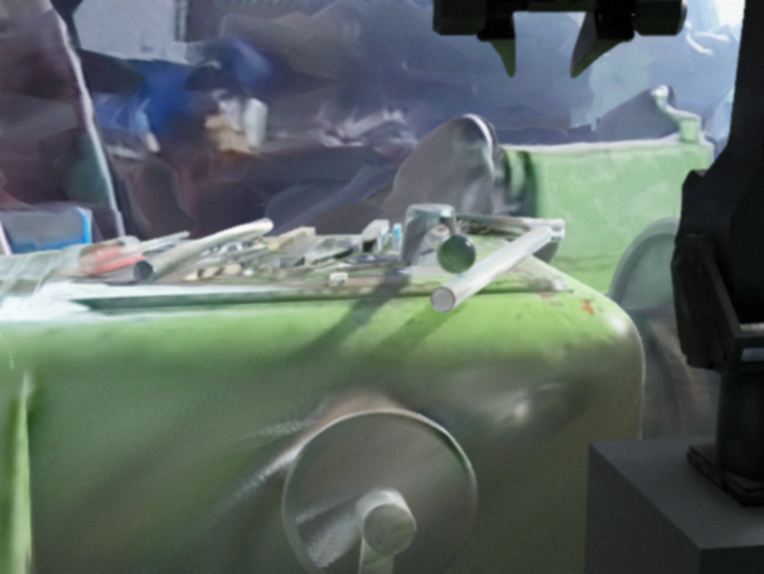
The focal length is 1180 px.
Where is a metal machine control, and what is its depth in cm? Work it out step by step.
Pixel: (377, 497)
Endpoints: (282, 490), (477, 490)
Apparent size = 477 - 282 = 195 px
True size ≈ 15.9 cm
Distance = focal length × true size / apparent size = 1180 × 15.9 / 195 = 96.2 cm
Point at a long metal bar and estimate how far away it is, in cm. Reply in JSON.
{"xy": [463, 284], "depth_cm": 91.3}
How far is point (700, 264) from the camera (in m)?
0.574
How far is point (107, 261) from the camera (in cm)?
106.2
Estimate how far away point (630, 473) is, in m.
0.609
